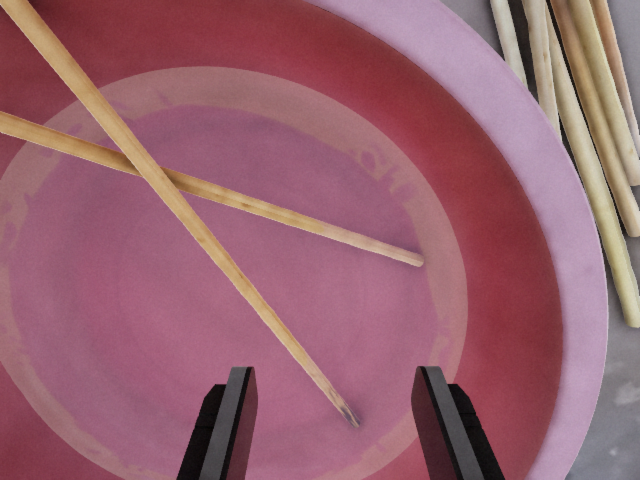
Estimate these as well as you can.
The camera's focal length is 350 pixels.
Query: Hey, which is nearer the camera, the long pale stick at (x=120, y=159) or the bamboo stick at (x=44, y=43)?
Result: The bamboo stick.
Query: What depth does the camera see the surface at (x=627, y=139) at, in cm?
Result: ~28.1 centimeters.
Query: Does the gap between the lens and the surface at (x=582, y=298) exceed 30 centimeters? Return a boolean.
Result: False
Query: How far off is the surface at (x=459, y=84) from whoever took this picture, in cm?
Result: ~16.0 centimeters.
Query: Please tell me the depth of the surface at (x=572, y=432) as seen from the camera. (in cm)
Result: ~21.5 centimeters.
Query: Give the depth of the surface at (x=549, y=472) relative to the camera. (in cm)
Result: ~22.3 centimeters.
